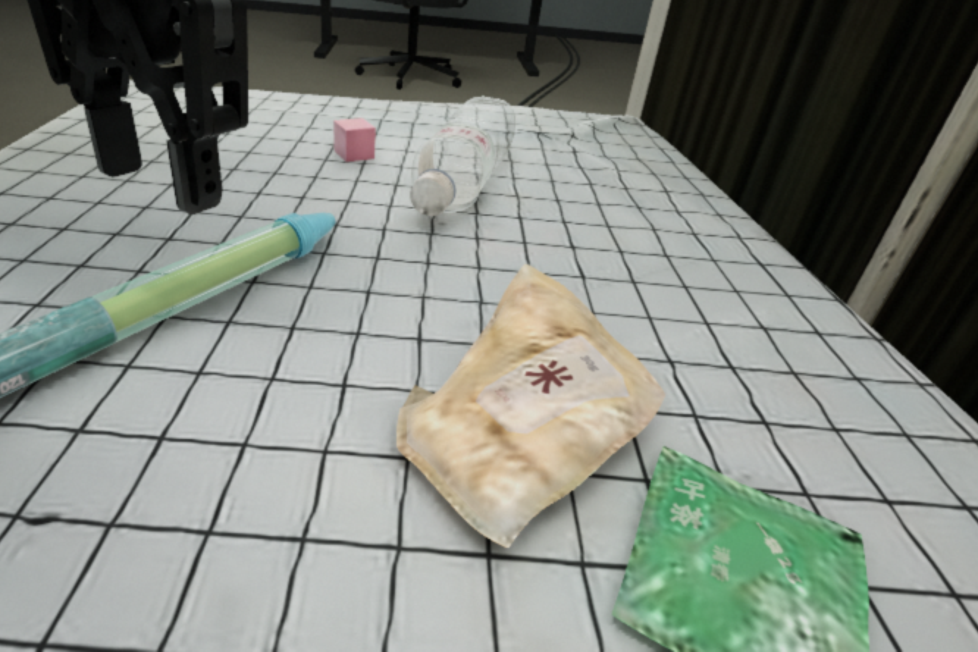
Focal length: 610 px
(1) For my lab report, what is the width of the tan snack bag at pixel (548, 370) (centimetres)? No need to be exact. Format: JSON
Solution: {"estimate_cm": 8}
(2) Which one is more distant from the lens: the pink cube at pixel (357, 147) or the green packet at pixel (737, 579)? Format: JSON
Solution: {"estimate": "pink cube"}
(3) How far back from the lens is the tan snack bag at pixel (548, 370) (centimetres)? No need to be exact. Format: JSON
Solution: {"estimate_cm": 29}
(4) Which is the more faraway one, the clear plastic water bottle at pixel (463, 154) or the green tube toy at pixel (175, 288)? Format: JSON
Solution: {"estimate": "clear plastic water bottle"}
